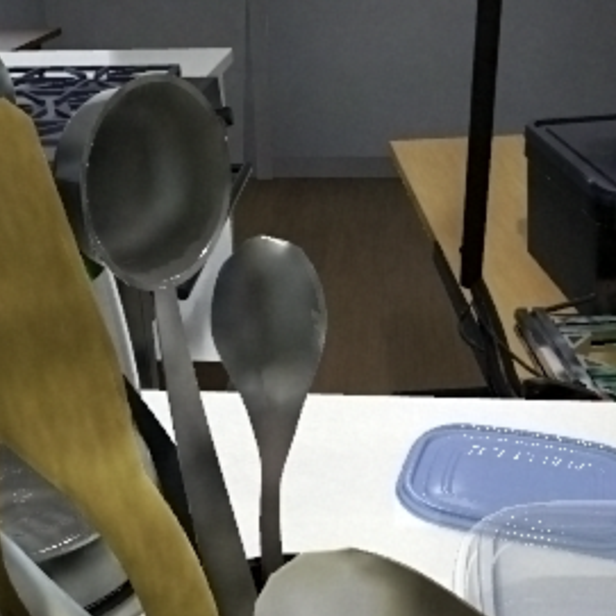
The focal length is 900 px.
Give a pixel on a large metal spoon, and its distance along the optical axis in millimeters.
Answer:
(276,308), 337 millimeters

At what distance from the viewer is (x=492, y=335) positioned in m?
1.147

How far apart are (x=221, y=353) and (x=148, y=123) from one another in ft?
0.296

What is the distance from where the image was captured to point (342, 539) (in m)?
0.549

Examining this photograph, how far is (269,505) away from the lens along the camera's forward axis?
0.337 m

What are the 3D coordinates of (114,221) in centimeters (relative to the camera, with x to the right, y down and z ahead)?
(-6.7, -3.0, 31.4)

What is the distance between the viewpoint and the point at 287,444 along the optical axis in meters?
0.343

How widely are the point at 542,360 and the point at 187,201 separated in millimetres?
826

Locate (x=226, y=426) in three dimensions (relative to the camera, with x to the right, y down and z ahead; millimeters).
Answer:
(-61, 89, 671)

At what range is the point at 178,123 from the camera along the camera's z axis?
32.4 centimetres

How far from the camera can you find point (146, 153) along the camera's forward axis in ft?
1.068

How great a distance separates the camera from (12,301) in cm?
25.7

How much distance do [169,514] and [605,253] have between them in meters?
0.950

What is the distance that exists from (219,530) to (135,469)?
0.040m

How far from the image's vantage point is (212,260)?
1.783 metres
